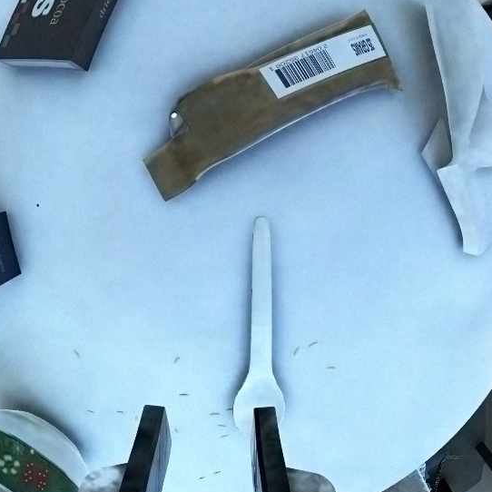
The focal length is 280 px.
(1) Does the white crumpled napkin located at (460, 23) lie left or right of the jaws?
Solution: Right
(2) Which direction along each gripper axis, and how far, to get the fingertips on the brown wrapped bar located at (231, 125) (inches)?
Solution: Right: 0.3 inches, up: 4.1 inches, forward: 2.2 inches
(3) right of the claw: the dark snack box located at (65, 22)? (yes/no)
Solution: No
